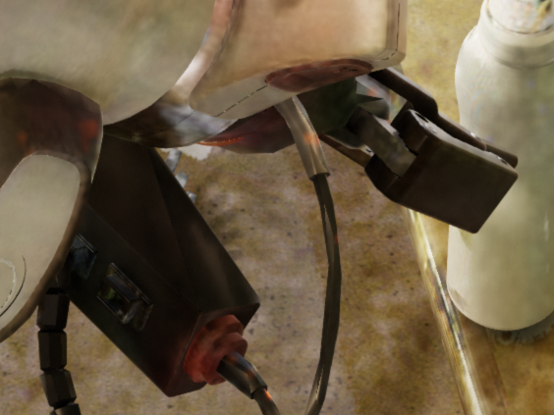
- From the camera's point of view, which is nearer: the white spray bottle at (530, 95) or the spot at pixel (85, 11)? Answer in a sentence.
- The spot at pixel (85, 11) is the nearer one.
- How far is the spot at pixel (323, 17) from where the picture was taken? Answer in a sentence.
- The depth is 0.811 metres.
- Where along the depth axis is the spot at pixel (30, 149), counting from the camera? Tell me briefly.
- About 0.753 metres from the camera.
- Which object lies further away from the lens, the spot at pixel (486, 256) or the spot at pixel (34, 75)? Tell me briefly.
- The spot at pixel (486, 256), by depth.
- Calculate the distance from the spot at pixel (34, 75) to the white spray bottle at (530, 95). Tell me briefly.
- Straight line: 0.315 metres.
